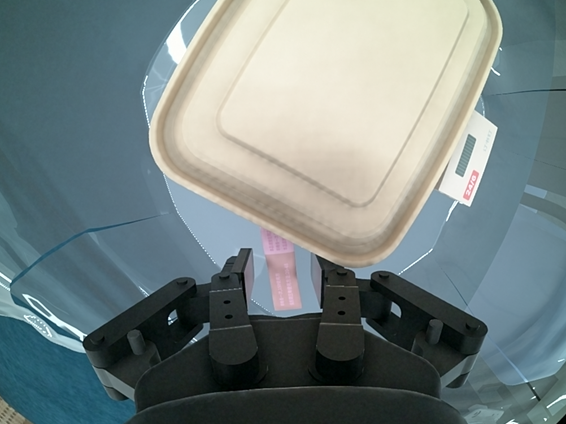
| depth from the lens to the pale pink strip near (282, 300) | 16.6 cm |
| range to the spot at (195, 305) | 10.7 cm |
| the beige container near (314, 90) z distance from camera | 9.1 cm |
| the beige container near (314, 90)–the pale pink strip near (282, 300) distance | 12.8 cm |
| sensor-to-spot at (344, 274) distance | 11.3 cm |
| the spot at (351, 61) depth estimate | 8.8 cm |
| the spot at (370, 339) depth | 7.2 cm |
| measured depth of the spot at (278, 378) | 5.8 cm |
